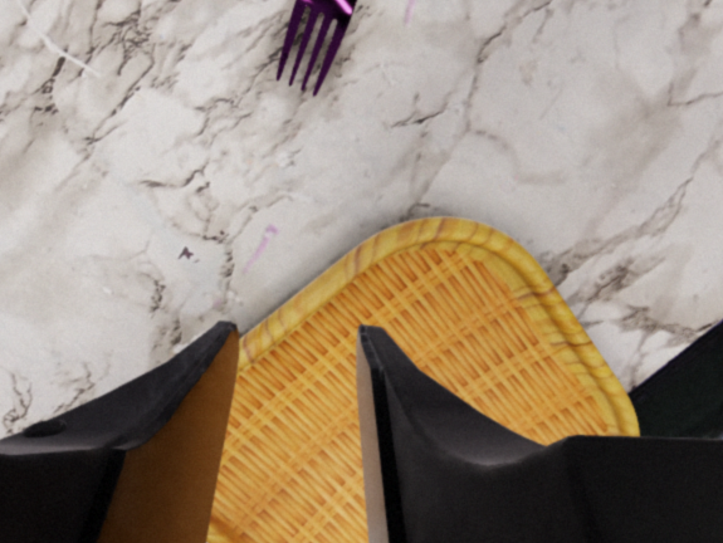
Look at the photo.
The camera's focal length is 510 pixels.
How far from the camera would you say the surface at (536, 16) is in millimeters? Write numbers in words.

two hundred thirty-one millimetres

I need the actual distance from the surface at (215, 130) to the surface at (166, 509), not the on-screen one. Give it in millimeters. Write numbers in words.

one hundred sixty-nine millimetres

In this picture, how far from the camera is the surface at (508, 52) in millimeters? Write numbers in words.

two hundred thirty-three millimetres

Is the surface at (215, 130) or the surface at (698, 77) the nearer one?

the surface at (215, 130)

